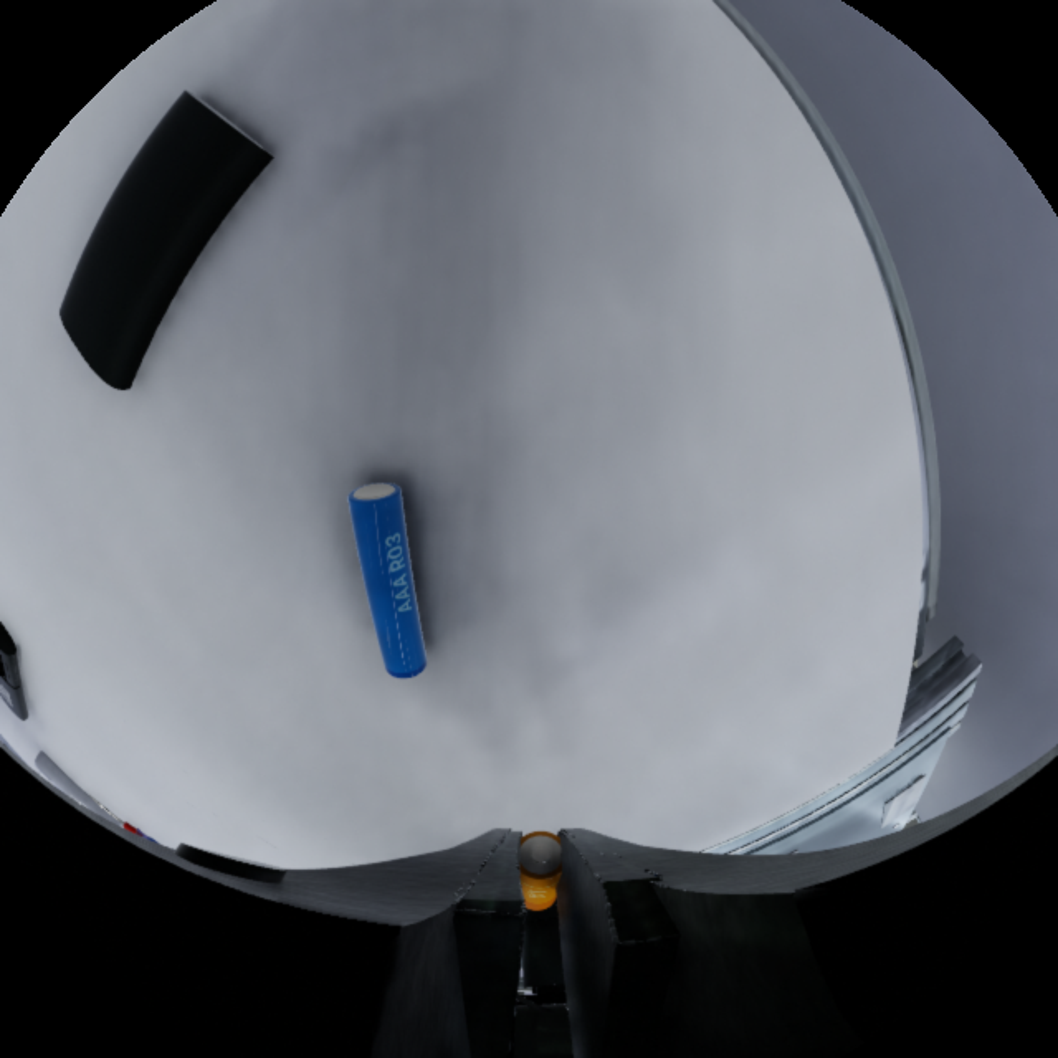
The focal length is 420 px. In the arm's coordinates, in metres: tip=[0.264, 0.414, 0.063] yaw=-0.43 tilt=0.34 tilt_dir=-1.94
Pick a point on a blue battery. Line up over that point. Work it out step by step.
Blue battery: at (377, 519)
Spot straight below the gripper: (533, 683)
Error right in the picture ~ -0.029 m
Error up in the picture ~ 0.052 m
Picture right, in the arm's axes = (cos(yaw), sin(yaw)) = (cos(-0.43), sin(-0.43)) = (0.909, -0.417)
Picture up, in the arm's axes = (-sin(yaw), cos(yaw)) = (0.417, 0.909)
Move = error right * picture right + error up * picture up = -0.029 * (0.909, -0.417) + 0.052 * (0.417, 0.909) = (-0.005, 0.059) m
Target = tip + move = (0.264, 0.414) + (-0.005, 0.059) = (0.259, 0.473) m
Length of the move = sqrt((-0.005)**2 + 0.059**2) = 0.059 m
Lined up before moving (within 0.02 m)? 0.059 >= 0.02, so no
